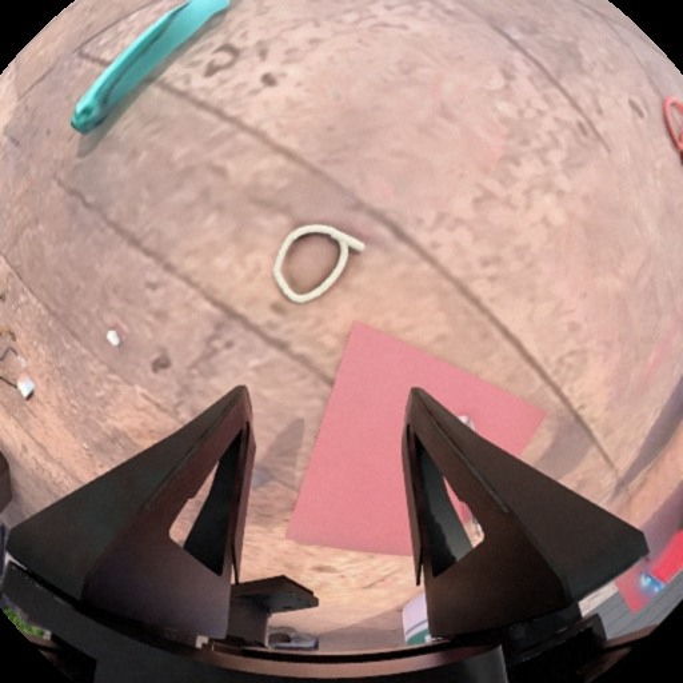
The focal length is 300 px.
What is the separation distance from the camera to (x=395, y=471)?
0.223 meters

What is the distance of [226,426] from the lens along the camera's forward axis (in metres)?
0.070

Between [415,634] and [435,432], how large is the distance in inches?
17.50

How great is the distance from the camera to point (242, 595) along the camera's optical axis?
0.264 m

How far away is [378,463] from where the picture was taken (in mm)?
219

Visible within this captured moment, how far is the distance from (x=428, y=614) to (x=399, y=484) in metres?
0.175

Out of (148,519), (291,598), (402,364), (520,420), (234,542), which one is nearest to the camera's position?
(148,519)

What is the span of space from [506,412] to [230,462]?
212mm

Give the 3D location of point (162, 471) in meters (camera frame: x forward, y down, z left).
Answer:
(0.045, 0.024, 0.033)

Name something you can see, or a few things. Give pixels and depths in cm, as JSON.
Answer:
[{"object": "turquoise handled screwdriver", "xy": [100, 104], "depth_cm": 10.7}, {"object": "white cable tie", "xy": [347, 242], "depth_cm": 16.4}]

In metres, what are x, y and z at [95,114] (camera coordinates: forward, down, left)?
(0.109, -0.154, 0.167)

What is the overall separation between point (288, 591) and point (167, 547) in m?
0.335

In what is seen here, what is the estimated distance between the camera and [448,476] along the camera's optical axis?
0.192 ft

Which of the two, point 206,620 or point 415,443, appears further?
point 415,443

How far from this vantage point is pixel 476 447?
58mm

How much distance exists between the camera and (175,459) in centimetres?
4.9

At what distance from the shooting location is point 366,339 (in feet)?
0.611

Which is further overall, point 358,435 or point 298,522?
point 298,522
